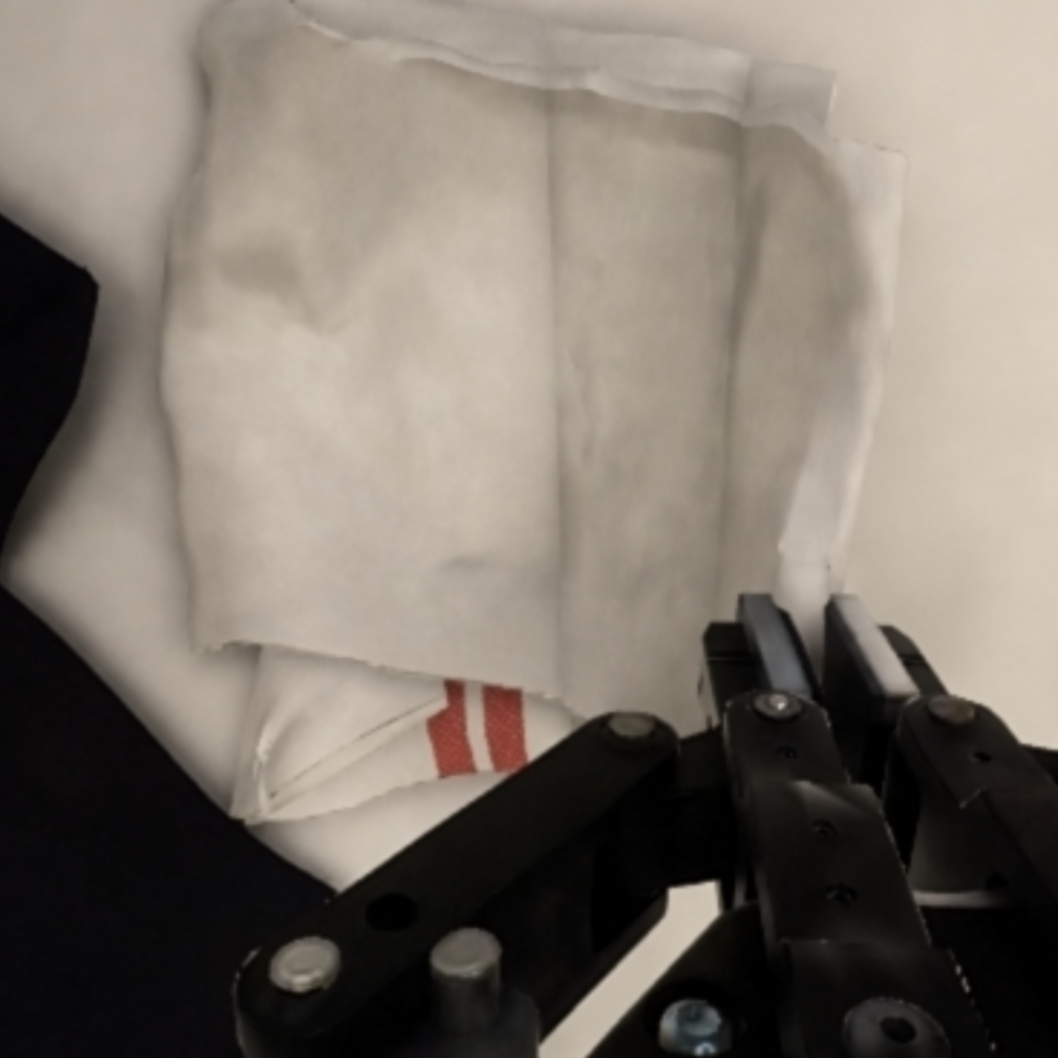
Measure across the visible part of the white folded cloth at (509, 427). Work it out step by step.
True size: about 17.6 cm
Edges: (461, 775), (565, 26)
Size in pixels = sqrt((565 - 461)^2 + (775 - 26)^2) = 756 px
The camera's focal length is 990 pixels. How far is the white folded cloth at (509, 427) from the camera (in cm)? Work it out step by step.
Distance from the camera = focal length * true size / size in pixels = 990 * 17.6 / 756 = 23.0 cm
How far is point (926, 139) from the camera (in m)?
0.217
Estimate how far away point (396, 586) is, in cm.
23.8
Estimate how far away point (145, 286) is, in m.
0.217
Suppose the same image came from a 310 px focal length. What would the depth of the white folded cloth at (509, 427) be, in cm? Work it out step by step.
Distance from the camera = focal length * true size / size in pixels = 310 * 17.6 / 756 = 7.2 cm
